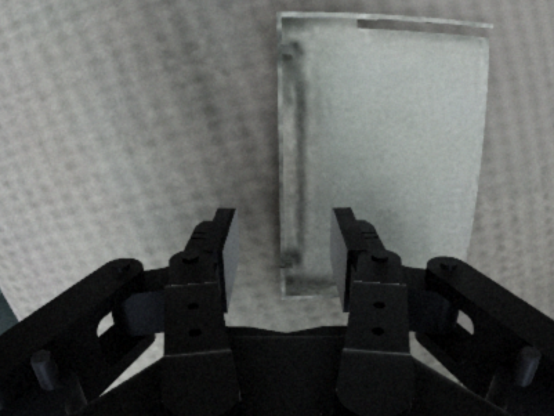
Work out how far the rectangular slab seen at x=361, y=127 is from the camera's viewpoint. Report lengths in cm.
Somewhere near 19.4 centimeters.
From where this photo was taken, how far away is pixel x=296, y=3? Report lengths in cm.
It's 17.5 centimeters away.
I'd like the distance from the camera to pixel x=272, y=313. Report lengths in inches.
That's 9.3 inches.
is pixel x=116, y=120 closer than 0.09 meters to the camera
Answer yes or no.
No.
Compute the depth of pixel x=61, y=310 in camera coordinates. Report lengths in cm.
Estimated at 9.0 centimeters.
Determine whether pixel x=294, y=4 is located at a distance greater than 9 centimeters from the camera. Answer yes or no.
Yes.
